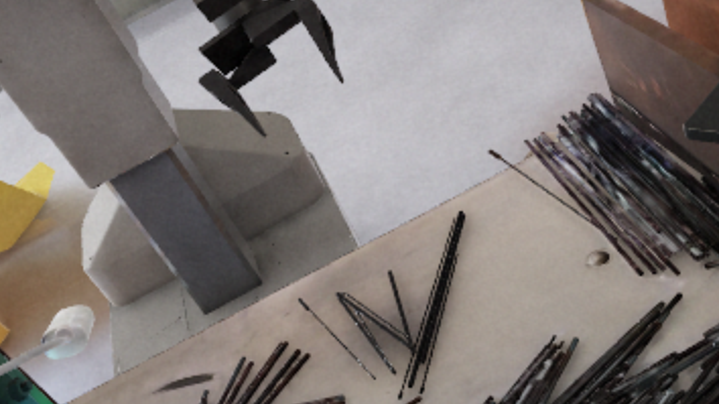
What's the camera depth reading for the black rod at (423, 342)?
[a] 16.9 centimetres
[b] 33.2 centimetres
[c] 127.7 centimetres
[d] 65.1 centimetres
d
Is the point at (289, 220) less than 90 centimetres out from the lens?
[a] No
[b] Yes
a
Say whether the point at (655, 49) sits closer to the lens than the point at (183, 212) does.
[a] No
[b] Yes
b
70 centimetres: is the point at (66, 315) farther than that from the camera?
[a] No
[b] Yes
a
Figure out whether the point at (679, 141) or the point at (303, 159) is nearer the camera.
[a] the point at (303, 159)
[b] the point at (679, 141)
b
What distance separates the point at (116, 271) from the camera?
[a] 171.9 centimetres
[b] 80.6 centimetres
a
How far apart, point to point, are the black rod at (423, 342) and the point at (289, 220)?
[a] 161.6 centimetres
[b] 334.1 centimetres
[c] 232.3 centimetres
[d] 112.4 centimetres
d
